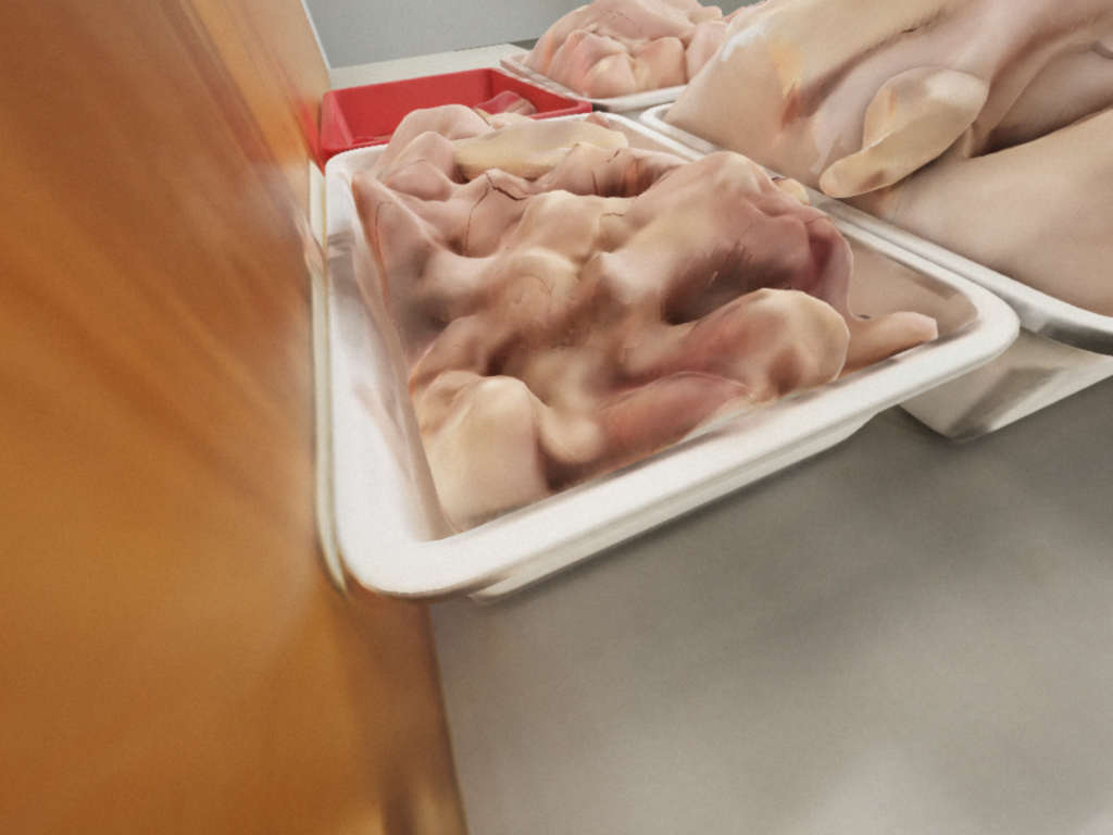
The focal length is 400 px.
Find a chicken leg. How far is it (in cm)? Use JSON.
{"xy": [920, 119], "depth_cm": 18.1}
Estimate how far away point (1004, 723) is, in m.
0.149
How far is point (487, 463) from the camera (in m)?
0.126
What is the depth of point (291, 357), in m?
0.132
